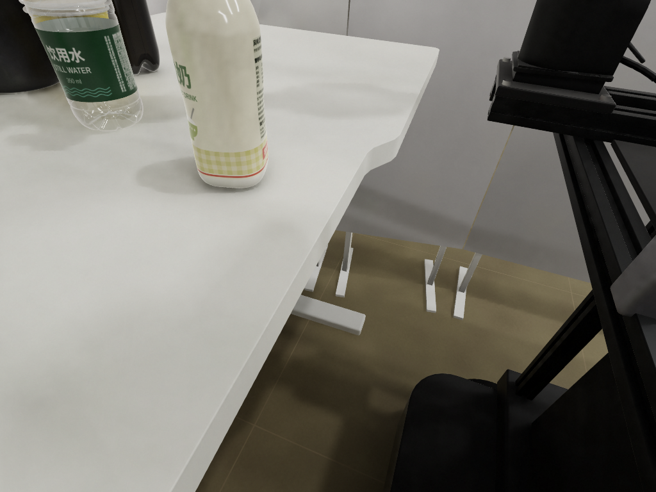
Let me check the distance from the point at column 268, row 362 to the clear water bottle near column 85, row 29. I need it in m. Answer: 0.858 m
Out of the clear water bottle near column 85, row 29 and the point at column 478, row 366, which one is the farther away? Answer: The point at column 478, row 366
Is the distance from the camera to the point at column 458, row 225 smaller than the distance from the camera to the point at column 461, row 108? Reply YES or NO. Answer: NO
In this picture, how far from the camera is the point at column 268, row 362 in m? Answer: 0.973 m
